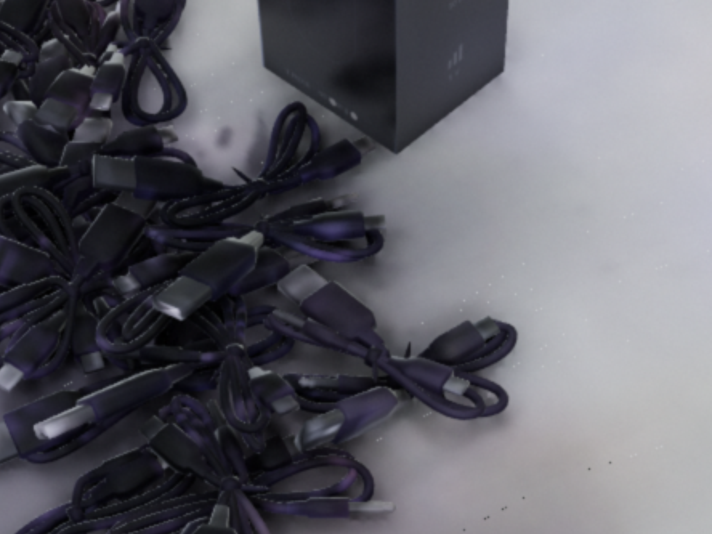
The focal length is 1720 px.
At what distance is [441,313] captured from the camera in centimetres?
55.5

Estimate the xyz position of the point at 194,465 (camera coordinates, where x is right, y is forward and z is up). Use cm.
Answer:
(-4.7, 50.3, -5.8)

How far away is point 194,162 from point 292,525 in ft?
0.470

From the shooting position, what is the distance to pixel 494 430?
52.5 centimetres

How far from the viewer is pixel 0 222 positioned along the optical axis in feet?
1.840

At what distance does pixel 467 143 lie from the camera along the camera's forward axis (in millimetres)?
603

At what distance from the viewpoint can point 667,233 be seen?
57.5 centimetres

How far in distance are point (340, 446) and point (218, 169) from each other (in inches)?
4.88

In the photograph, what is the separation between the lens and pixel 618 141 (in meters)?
0.602

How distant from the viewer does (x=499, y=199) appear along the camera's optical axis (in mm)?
586

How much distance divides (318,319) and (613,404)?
9.4 centimetres

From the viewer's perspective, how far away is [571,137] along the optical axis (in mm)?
604

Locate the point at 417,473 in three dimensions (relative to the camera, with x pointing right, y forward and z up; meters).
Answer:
(0.018, 0.515, -0.062)
